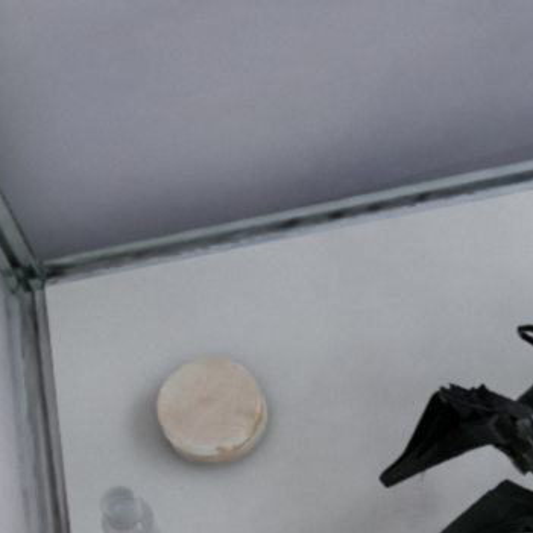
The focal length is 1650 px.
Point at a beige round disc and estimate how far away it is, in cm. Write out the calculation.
Pixel: (225, 409)
Edges: (156, 406), (260, 406)
Size in the image = 260 − 156 = 104 px
Actual size ≈ 8.7 cm
Depth = focal length × actual size / size in the image = 1650 × 8.7 / 104 = 138.0 cm
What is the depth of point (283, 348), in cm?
142.4
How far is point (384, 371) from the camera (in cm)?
140.7
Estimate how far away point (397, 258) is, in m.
1.458
